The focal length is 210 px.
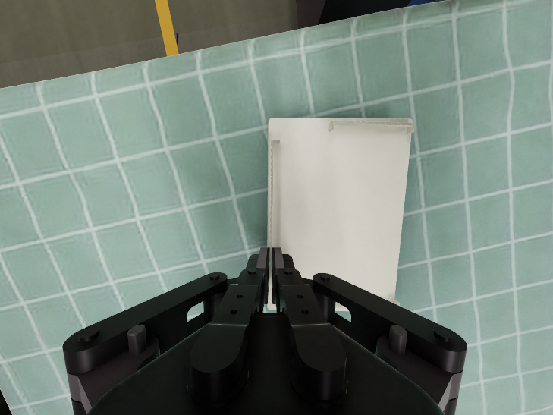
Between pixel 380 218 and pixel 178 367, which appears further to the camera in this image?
pixel 380 218

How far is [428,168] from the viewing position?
176 mm

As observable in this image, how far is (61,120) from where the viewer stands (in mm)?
158

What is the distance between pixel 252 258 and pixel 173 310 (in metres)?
0.065

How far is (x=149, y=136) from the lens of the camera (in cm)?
16.3

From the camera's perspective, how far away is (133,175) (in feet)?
0.547

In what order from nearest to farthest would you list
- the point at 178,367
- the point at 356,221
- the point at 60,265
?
the point at 178,367
the point at 356,221
the point at 60,265

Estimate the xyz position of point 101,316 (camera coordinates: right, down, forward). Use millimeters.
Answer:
(-153, 95, 184)

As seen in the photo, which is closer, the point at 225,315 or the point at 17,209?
the point at 225,315

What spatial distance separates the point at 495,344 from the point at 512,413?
0.087 m

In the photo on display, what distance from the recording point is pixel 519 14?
0.161m

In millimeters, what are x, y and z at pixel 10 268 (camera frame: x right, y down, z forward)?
(-219, 51, 174)

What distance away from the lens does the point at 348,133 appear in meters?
0.144

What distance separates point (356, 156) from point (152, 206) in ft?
0.531

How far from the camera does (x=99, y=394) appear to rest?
5.6cm

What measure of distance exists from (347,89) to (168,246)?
192 mm

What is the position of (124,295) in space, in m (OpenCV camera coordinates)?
(-0.131, 0.076, 0.182)

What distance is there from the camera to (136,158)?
0.165m

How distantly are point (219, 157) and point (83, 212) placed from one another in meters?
0.119

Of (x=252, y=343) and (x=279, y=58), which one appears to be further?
(x=279, y=58)

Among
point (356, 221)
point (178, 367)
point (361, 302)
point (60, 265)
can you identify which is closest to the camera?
point (178, 367)

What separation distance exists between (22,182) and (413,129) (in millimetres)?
290

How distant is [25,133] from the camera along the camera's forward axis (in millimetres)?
159
